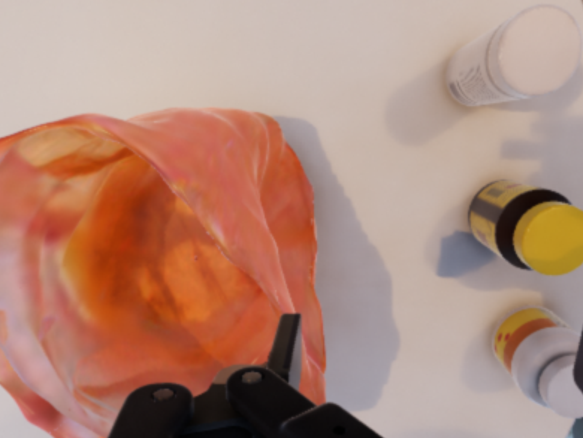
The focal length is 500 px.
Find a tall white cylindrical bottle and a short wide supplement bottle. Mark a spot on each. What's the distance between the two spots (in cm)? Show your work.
Tall white cylindrical bottle: pixel (470, 68), depth ≈ 29.7 cm
Short wide supplement bottle: pixel (514, 347), depth ≈ 36.9 cm
Offset across the image ≈ 18.2 cm
Depth offset = 36.9 - 29.7 = 7.2 cm
Straight-line distance = sqrt(offset across the image^2 + depth offset^2) = sqrt(18.2^2 + 7.2^2) = 19.6 cm
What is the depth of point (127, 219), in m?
0.38
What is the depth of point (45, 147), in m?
0.25
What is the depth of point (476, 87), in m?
0.30
